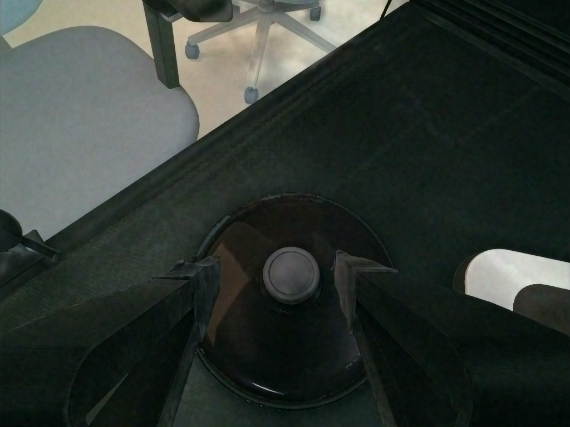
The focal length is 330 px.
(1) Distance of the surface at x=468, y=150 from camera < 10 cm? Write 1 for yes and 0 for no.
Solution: 0
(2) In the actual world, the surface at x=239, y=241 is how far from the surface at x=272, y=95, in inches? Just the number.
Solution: 5.0
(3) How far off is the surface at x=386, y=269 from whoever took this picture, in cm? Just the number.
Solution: 9.6
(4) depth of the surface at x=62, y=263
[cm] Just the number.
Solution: 18.5
